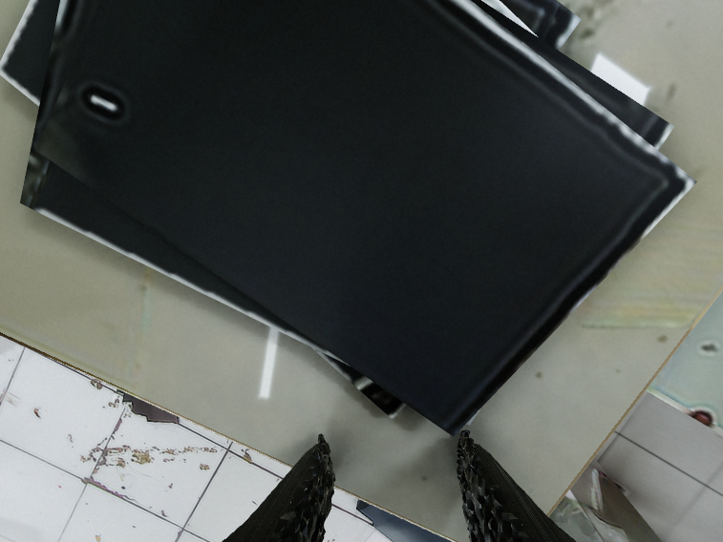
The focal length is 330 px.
[request] Quick one: the surface at (184,96) or the surface at (388,487), which is farther out from the camera?
[reply] surface at (388,487)
[request] what depth is the surface at (295,156) at
I need it in mm. Digits only.
[reply] 73
[request] Please tell me the depth of the black rectangular panels at (260,164) as seen from the camera. I need it in mm. Digits only.
[reply] 74
[request] Taking depth into account, what's the distance between the surface at (306,494) and the black rectangular panels at (260,164)? I need it in mm. Digits only.
[reply] 71
